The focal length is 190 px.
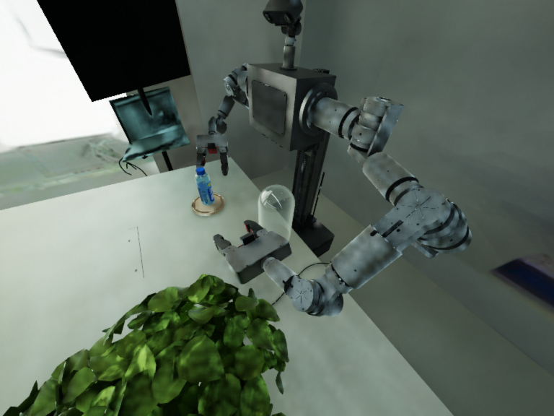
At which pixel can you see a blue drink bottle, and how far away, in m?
(205, 185), 0.930 m

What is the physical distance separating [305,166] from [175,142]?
3.161ft

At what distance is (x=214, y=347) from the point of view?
1.063ft

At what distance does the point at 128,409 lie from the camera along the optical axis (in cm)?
28.7

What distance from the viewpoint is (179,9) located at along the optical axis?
4.174 feet

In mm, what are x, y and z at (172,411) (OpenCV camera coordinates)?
(-183, 357, 336)

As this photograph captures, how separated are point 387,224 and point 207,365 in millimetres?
393

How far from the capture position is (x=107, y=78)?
92.0 cm

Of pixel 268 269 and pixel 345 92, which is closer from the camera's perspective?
pixel 268 269

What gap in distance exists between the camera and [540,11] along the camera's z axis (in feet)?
2.619

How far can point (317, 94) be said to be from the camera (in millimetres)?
616

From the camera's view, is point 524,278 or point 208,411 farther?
point 524,278

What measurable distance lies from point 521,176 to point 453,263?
710mm

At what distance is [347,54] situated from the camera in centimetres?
151.8

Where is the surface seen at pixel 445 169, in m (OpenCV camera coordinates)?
(1.104, -0.253, 1.252)

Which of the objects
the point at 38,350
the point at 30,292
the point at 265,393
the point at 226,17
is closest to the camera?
the point at 265,393

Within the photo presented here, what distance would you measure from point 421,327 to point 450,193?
0.938m

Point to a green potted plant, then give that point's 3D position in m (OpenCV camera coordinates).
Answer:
(198, 352), at (-0.130, 0.240, 0.317)

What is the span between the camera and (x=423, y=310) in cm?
141.3

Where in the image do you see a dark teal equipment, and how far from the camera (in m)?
(166, 131), 1.390 m
